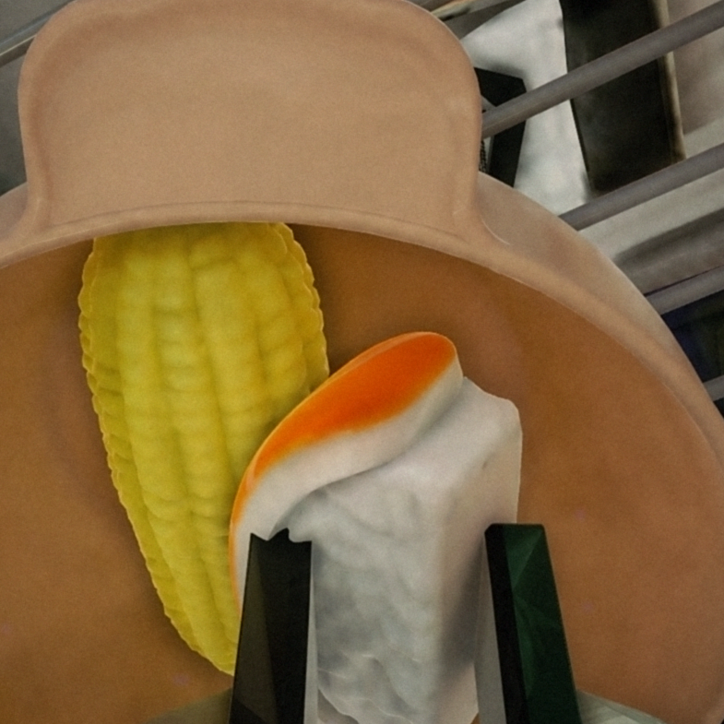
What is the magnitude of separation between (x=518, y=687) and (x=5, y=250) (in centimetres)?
6.6

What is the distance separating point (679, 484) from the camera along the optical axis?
0.142m

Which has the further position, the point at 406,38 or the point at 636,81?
the point at 636,81

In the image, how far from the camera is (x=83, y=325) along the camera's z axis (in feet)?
0.426

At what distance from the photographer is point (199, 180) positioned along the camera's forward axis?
0.093 metres

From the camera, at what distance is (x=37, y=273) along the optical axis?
0.479 ft

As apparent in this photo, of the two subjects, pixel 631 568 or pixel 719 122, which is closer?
pixel 631 568

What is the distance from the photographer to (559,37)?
0.482 m

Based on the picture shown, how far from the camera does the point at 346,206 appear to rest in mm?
94

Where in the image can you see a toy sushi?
[391,519]

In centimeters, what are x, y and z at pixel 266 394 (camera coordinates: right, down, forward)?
(-1.2, 0.4, 12.7)

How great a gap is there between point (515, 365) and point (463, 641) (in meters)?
0.048

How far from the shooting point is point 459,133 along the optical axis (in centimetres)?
9.2

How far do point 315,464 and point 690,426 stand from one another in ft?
0.160

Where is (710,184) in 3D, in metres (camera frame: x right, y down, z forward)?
(0.207, -0.105, 0.611)

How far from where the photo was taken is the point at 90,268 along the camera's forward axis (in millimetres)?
126

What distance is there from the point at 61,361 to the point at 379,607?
0.069 meters

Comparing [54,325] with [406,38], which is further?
[54,325]
